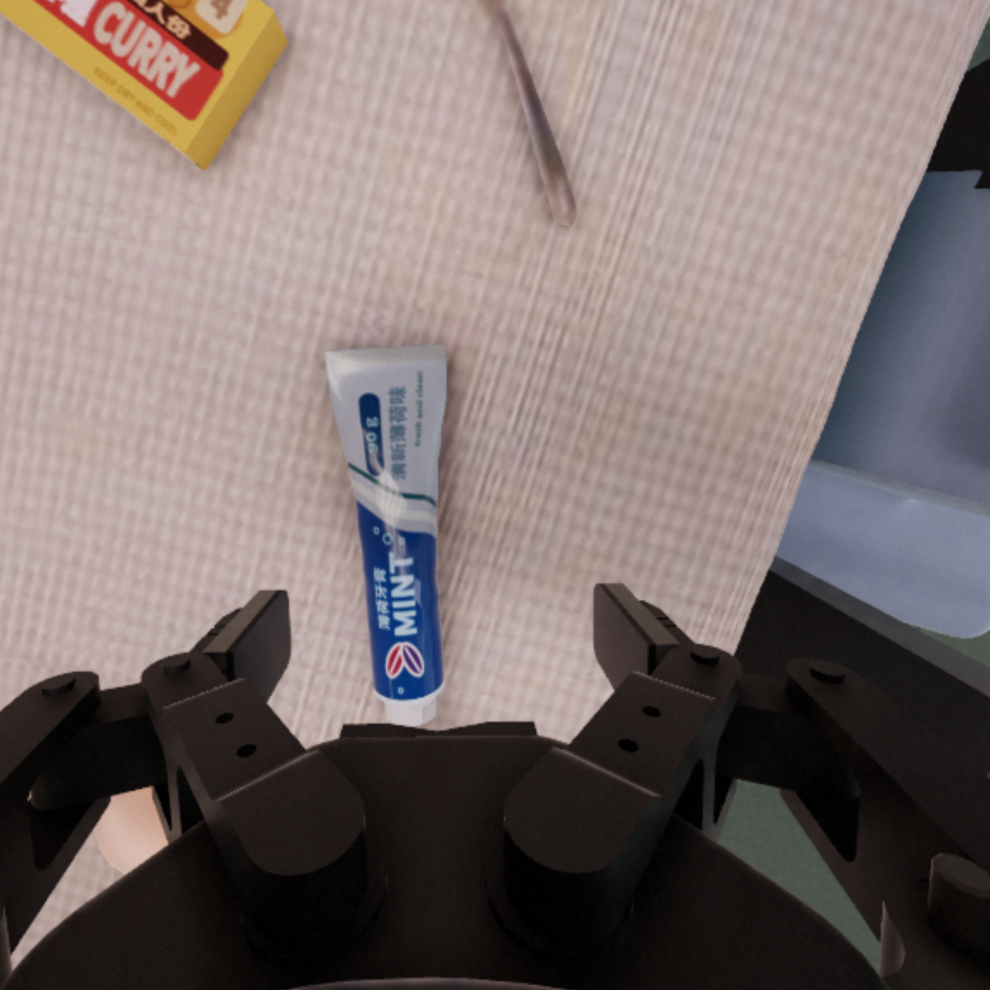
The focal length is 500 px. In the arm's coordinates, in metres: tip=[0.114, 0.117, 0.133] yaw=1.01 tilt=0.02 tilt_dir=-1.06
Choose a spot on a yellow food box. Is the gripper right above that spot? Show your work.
Yellow food box: at (130, 18)
Spot straight below the gripper: (443, 513)
Gap right in the image: about -0.126 m
Gap up in the image: about 0.221 m
Image right, in the arm's axes = (cos(yaw), sin(yaw)) = (cos(1.01), sin(1.01)) = (0.532, 0.847)
Image up, in the arm's axes = (-sin(yaw), cos(yaw)) = (-0.847, 0.532)
Move = gap right * image right + gap up * image up = -0.126 * (0.532, 0.847) + 0.221 * (-0.847, 0.532) = (-0.254, 0.011) m
Goal = tip + move = (0.114, 0.117) + (-0.254, 0.011) = (-0.140, 0.128) m
Length of the move = sqrt((-0.254)^2 + 0.011^2) = 0.254 m
Lined up (within 0.02 m)? 0.254 >= 0.02, so no
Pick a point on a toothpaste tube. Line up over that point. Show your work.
Toothpaste tube: at (393, 398)
Spot straight below the gripper: (443, 513)
Gap right in the image: about -0.022 m
Gap up in the image: about 0.059 m
Image right, in the arm's axes = (cos(yaw), sin(yaw)) = (cos(1.01), sin(1.01)) = (0.532, 0.847)
Image up, in the arm's axes = (-sin(yaw), cos(yaw)) = (-0.847, 0.532)
Move = gap right * image right + gap up * image up = -0.022 * (0.532, 0.847) + 0.059 * (-0.847, 0.532) = (-0.062, 0.013) m
Goal = tip + move = (0.114, 0.117) + (-0.062, 0.013) = (0.052, 0.130) m
Length of the move = sqrt((-0.062)^2 + 0.013^2) = 0.063 m
Lined up to begin with (within 0.02 m)? 0.063 >= 0.02, so no
